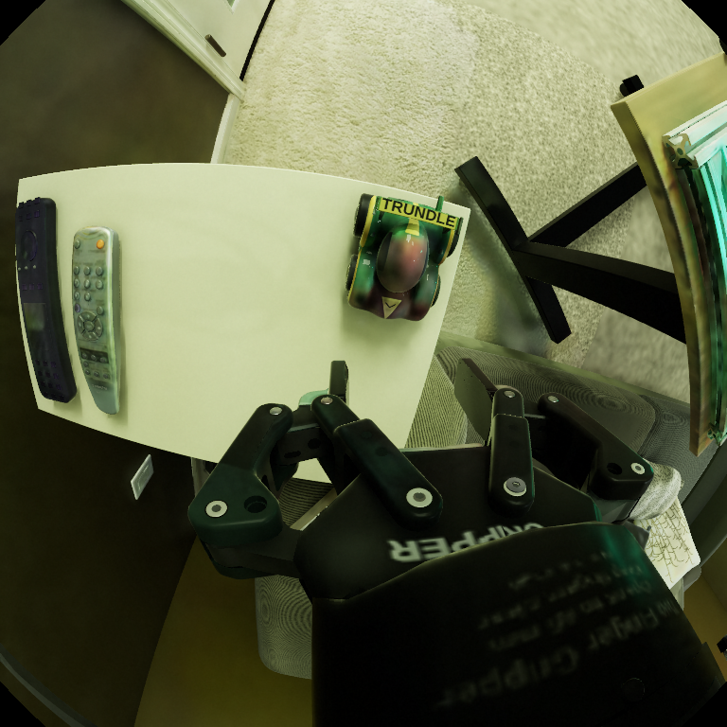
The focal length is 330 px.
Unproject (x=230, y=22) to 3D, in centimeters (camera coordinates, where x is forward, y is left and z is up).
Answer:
(45.1, 32.2, 82.7)

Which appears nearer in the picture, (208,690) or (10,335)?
(10,335)

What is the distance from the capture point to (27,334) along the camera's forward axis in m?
0.205

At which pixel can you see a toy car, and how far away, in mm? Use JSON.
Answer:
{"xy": [390, 234], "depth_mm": 179}

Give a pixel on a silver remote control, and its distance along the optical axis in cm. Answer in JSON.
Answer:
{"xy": [101, 373], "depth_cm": 22.4}

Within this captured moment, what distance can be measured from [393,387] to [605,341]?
124.8cm

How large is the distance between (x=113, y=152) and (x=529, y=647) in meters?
0.669

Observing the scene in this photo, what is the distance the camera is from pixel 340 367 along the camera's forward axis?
0.498ft

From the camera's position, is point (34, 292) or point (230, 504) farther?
point (34, 292)

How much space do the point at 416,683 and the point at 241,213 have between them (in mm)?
246

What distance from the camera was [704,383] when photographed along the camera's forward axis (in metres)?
0.312

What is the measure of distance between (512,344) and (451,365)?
46.6 centimetres

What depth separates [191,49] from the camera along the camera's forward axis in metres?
0.387

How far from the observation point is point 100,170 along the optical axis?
177 mm

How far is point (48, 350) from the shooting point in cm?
21.3

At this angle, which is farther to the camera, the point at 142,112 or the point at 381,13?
the point at 381,13

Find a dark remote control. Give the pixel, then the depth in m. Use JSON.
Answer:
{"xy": [31, 278], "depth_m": 0.186}

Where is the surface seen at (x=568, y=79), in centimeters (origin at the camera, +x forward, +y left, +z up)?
(68.1, -70.0, 97.1)

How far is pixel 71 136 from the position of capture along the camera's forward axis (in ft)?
0.840

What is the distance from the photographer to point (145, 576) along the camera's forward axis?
0.719 meters
